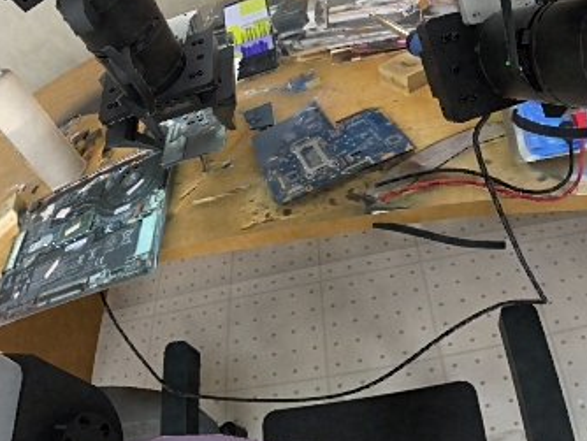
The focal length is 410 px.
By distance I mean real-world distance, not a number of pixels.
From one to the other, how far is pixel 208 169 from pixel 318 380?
2.469ft

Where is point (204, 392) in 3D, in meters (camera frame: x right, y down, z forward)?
(-0.278, 0.499, 1.141)

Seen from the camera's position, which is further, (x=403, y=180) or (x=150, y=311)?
(x=150, y=311)

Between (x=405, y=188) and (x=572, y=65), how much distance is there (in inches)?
9.56

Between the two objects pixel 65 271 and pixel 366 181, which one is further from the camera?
pixel 65 271

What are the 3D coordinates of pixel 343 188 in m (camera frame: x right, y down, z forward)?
(0.049, -0.032, 0.411)

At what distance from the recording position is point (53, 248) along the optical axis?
0.510 metres

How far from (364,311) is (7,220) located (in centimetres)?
92.3

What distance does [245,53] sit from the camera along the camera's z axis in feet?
2.109

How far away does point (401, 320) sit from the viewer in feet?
3.567

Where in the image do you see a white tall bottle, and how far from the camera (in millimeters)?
(16, 116), 525 millimeters

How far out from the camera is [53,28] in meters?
1.089

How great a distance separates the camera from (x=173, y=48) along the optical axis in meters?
0.289

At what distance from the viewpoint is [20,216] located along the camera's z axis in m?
0.608

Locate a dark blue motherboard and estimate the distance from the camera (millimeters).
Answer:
(289, 162), 452 millimeters

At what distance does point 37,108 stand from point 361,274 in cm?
96.8

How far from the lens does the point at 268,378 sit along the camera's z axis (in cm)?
110.6

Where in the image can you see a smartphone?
(246, 34)

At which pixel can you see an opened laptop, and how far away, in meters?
[95, 255], 0.459 meters

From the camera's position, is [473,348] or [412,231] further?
[473,348]

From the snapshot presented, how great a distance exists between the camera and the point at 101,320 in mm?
1473
